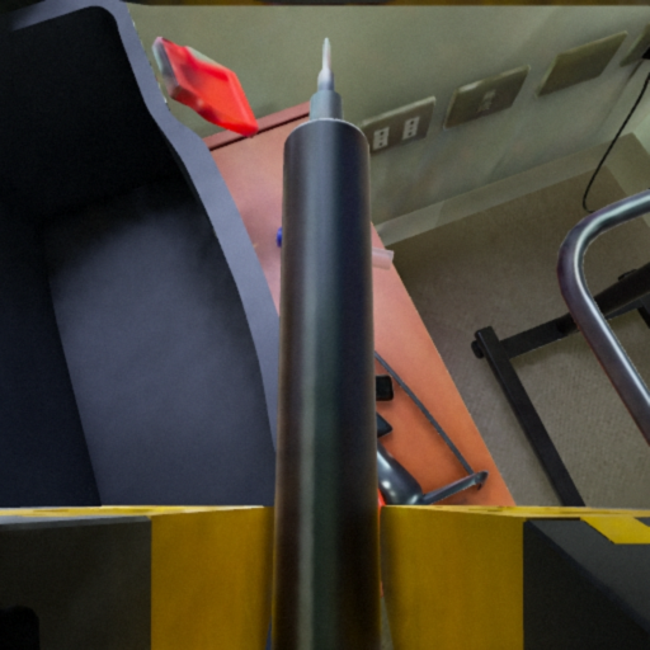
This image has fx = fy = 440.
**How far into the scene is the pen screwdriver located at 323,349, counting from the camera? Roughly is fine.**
Looks like 0.08 meters.

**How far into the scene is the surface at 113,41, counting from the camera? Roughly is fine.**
Looks like 0.28 meters.

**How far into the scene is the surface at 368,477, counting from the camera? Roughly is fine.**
Looks like 0.08 meters.

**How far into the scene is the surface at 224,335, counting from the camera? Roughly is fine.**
Looks like 0.36 meters.

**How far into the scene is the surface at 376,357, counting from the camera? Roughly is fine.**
Looks like 0.34 meters.

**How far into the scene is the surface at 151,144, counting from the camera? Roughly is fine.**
Looks like 0.37 meters.

